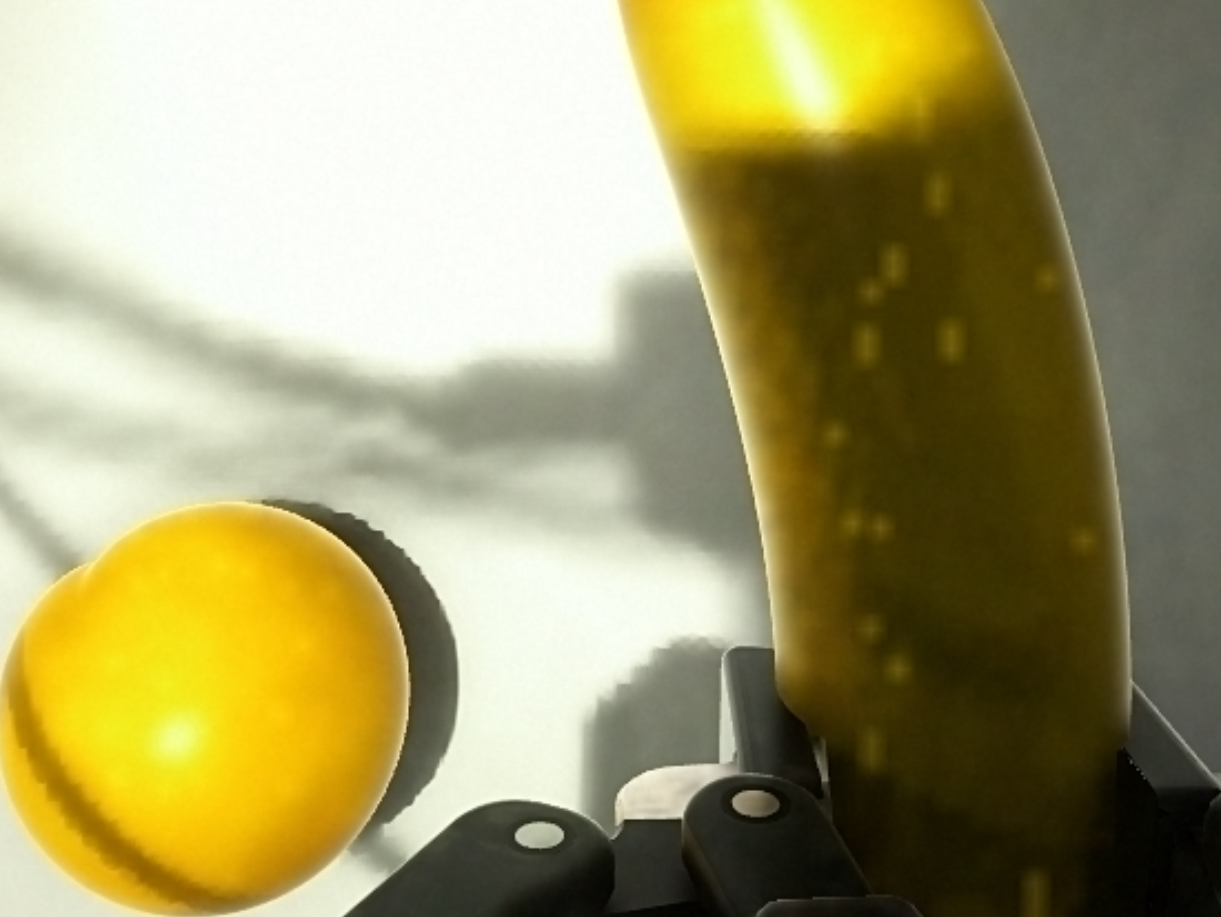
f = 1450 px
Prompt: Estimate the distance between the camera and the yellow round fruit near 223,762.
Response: About 190 mm

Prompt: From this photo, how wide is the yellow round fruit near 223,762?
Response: About 59 mm

